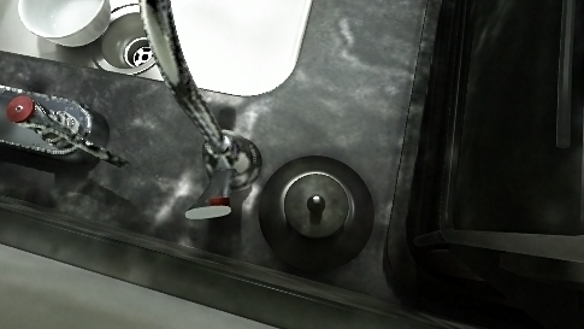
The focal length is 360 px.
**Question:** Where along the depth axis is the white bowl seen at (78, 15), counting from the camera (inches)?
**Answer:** 18.9 in

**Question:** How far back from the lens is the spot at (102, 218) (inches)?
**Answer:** 10.4 in

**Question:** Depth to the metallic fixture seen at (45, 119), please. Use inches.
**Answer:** 8.5 in

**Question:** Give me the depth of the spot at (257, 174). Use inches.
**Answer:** 10.3 in

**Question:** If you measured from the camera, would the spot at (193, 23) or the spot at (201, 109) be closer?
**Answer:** the spot at (201, 109)

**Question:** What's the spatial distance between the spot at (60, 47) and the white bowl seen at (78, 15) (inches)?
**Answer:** 2.1 in

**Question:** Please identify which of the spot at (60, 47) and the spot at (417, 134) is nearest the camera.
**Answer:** the spot at (417, 134)

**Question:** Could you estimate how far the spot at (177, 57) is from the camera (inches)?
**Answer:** 5.2 in

